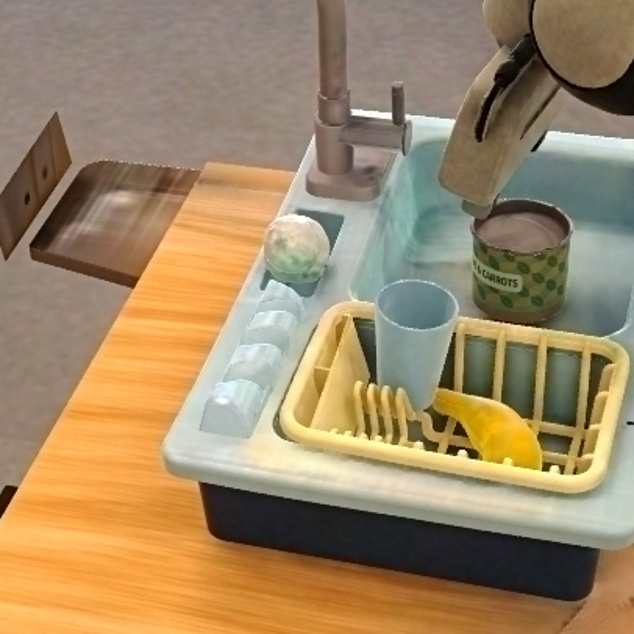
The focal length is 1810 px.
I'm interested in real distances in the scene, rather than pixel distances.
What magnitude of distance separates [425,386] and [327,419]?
0.220 feet

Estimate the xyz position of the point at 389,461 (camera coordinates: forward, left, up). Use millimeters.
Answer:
(999, -40, -79)

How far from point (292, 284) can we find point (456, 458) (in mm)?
251

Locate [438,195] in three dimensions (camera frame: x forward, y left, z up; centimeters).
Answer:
(129.2, -8.6, 8.6)

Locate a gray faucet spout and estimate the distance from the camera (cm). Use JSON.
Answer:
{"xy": [330, 102], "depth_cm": 118.4}

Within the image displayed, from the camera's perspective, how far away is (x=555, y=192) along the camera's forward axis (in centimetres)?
127.3

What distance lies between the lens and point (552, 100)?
1095 millimetres

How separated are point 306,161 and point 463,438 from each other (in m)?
0.264

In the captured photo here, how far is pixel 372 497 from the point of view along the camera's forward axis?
3.228ft

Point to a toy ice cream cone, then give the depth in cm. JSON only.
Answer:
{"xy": [289, 261], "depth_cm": 111.7}

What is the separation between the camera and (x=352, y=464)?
100.2 cm

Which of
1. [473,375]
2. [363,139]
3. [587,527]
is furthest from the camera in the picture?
[363,139]

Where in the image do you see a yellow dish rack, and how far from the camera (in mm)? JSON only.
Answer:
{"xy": [317, 380], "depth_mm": 1066}

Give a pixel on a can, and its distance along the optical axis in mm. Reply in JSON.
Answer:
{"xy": [497, 278], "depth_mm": 1173}

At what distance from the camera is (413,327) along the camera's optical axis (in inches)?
42.74

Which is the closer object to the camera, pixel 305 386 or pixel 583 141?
pixel 305 386

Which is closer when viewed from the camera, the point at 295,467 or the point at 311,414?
the point at 295,467

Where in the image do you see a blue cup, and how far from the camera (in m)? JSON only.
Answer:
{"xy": [406, 363], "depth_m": 1.051}

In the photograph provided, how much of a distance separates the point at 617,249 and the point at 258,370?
328mm

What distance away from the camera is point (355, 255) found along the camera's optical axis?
116.2 cm

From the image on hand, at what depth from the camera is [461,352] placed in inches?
42.90

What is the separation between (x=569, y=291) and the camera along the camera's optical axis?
1.218 meters
